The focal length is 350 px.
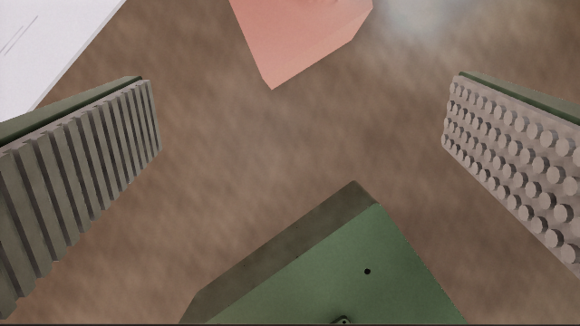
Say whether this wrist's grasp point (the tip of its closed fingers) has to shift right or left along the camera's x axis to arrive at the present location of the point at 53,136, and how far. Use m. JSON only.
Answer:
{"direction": "left", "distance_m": 0.044}

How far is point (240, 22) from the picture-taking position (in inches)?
26.50

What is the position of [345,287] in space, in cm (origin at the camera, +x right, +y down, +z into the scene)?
(10.7, 23.9, 67.0)

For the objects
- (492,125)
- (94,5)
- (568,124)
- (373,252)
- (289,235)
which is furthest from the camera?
(289,235)

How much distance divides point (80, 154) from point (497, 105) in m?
0.09

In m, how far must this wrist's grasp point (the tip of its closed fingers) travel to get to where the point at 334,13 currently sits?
0.61

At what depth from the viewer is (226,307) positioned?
684 millimetres

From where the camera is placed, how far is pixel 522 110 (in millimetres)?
70

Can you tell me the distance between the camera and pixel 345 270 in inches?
26.21

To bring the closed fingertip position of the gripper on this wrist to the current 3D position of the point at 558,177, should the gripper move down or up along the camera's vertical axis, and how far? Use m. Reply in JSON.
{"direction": "down", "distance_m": 0.023}

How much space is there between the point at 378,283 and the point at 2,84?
0.63 metres

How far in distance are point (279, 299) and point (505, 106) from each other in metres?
0.66

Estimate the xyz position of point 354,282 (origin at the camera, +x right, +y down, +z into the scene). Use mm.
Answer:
(124, 230, 668)

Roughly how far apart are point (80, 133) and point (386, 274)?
673 millimetres

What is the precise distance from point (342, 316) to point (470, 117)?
0.66 meters

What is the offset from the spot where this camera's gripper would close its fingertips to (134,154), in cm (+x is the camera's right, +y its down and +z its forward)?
(-4.4, 1.9, -2.7)

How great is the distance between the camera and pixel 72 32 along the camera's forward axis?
0.835 feet

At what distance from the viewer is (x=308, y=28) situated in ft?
2.20

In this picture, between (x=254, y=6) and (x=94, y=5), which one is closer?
(x=94, y=5)

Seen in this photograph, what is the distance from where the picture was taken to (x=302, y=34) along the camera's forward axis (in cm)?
67.2

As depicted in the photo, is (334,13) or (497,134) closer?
(497,134)

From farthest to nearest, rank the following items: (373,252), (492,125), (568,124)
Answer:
(373,252), (492,125), (568,124)

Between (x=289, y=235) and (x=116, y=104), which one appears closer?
(x=116, y=104)

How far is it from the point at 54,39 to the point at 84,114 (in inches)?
9.49

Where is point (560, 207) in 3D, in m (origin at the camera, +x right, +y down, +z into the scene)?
(0.045, 0.008, 0.059)

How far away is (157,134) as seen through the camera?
0.11 meters

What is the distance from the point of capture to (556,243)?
59mm
